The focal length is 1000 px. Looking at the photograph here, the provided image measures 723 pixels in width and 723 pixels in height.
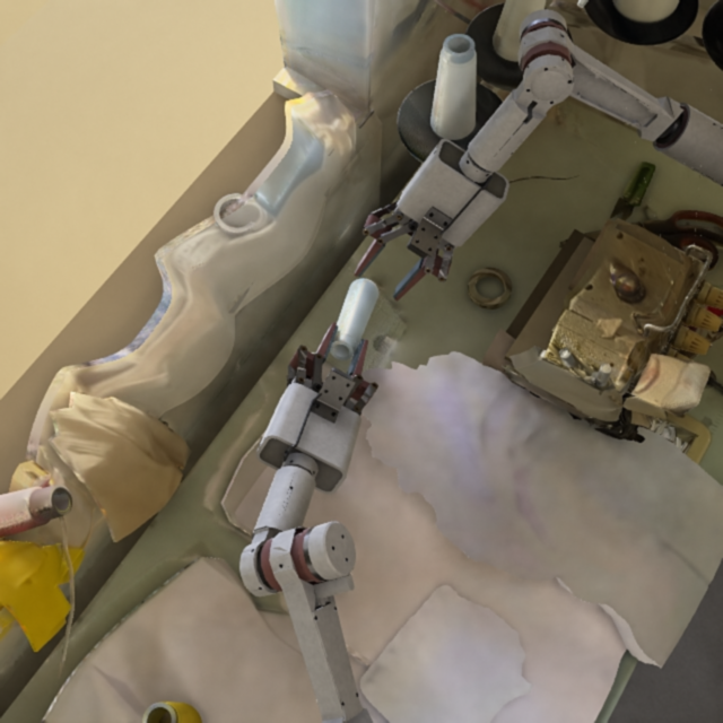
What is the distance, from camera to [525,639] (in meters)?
1.10

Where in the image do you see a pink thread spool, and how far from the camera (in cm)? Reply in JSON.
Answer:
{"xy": [38, 506], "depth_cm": 96.1}

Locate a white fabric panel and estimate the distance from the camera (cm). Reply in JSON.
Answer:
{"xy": [433, 672], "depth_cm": 108.3}

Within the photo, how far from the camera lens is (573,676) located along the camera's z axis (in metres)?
1.08

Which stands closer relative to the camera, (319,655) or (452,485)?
(319,655)

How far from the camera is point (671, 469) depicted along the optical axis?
42.86 inches

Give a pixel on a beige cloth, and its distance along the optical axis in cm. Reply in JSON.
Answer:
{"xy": [101, 451], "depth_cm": 103.7}

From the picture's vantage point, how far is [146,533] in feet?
3.81

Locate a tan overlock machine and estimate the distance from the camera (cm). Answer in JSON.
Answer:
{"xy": [598, 298], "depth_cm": 105.3}

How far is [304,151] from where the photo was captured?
3.946ft

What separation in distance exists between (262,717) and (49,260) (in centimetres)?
206.7

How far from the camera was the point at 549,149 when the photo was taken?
138.9 centimetres

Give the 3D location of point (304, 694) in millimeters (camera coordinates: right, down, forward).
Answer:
(-62, 361, 1080)

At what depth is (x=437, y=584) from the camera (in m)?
1.12

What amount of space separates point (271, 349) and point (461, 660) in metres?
0.49

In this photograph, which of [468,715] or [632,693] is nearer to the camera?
[468,715]

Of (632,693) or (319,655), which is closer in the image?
(319,655)

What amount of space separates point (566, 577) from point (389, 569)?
199 mm

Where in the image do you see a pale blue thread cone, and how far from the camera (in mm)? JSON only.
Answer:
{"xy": [357, 301], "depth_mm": 1143}

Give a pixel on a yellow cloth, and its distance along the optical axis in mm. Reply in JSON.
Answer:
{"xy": [23, 564], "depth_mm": 978}

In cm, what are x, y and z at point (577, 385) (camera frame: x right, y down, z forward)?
(22.4, 2.5, 102.9)

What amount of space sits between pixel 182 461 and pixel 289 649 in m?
0.24

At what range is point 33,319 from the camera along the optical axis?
277.6 centimetres
